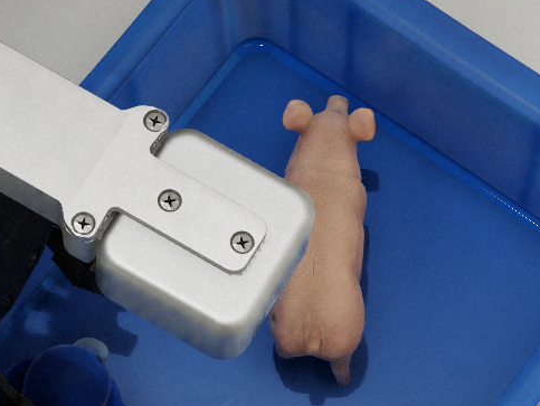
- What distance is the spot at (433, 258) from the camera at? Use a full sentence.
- Looking through the camera, the spot at (433, 258) is about 0.830 meters away.
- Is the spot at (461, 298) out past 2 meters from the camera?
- No.
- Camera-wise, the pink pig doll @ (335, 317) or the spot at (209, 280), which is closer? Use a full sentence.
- Of the pink pig doll @ (335, 317) and the spot at (209, 280), nearest the camera position is the spot at (209, 280).
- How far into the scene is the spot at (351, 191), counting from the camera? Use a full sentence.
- The range from the camera to the spot at (351, 191) is 0.793 meters.
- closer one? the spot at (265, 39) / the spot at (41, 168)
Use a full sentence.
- Checking the spot at (265, 39) against the spot at (41, 168), the one with less depth is the spot at (41, 168).
